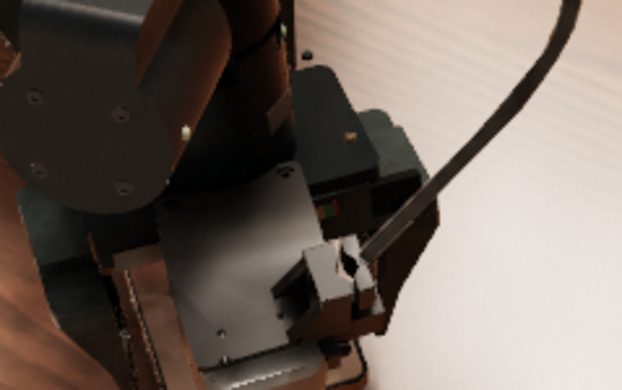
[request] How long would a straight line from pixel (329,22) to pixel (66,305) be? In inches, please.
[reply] 9.4 inches
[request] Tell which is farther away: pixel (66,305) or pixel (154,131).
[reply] Pixel (66,305)
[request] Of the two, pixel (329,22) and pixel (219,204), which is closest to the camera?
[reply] Pixel (219,204)
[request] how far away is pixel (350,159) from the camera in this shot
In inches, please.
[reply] 29.3 inches
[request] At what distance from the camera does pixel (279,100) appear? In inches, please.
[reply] 28.6 inches
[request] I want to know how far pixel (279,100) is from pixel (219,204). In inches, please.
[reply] 1.6 inches
